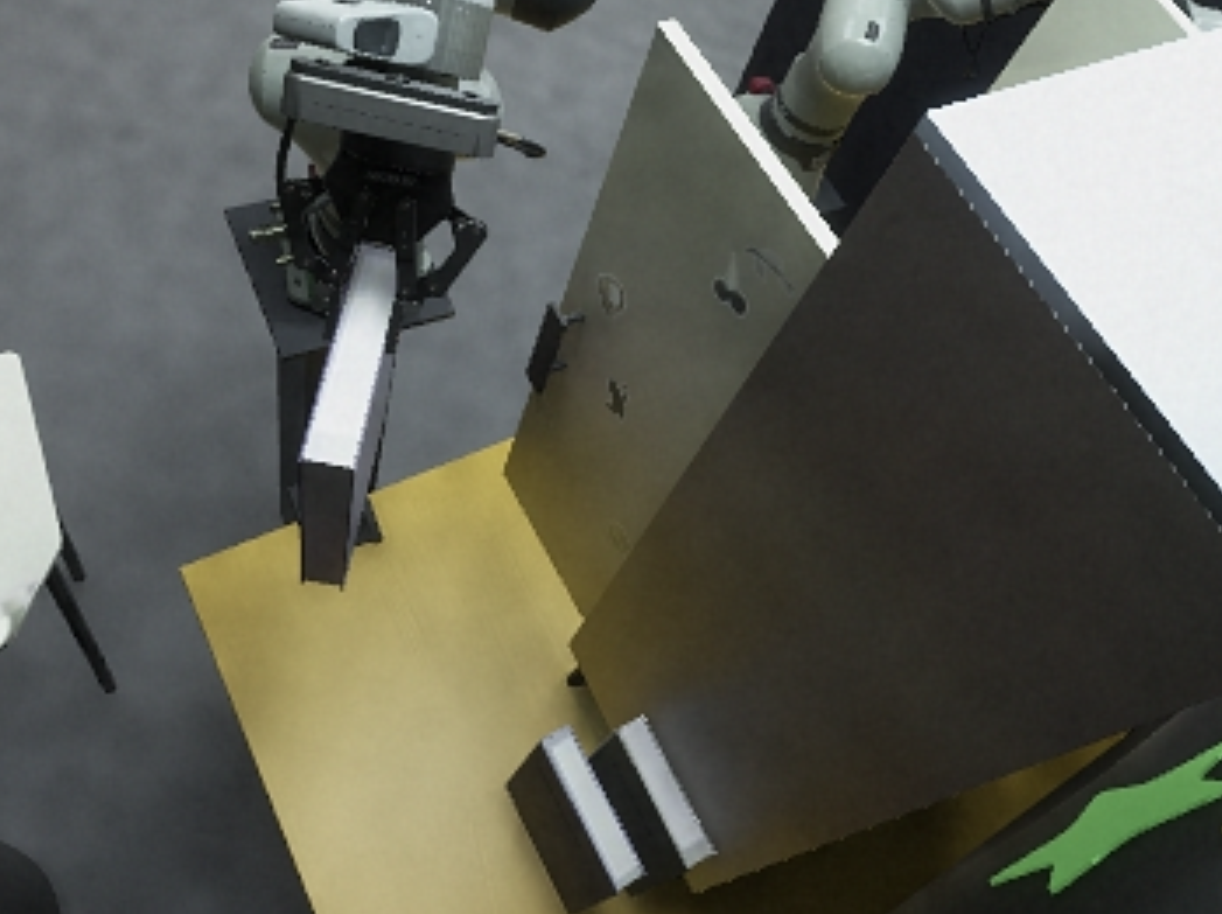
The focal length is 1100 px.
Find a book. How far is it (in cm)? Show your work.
Location: (579, 800)
Edges: (532, 750), (608, 897)
Span in the image = sqrt((608 - 532)^2 + (897 - 750)^2) = 165 px
Real span: about 16.5 cm
Distance = focal length * real span / span in the image = 1100 * 16.5 / 165 = 110.0 cm
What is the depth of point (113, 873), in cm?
182.0
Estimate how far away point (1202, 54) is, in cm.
67.0
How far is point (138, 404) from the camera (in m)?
2.247
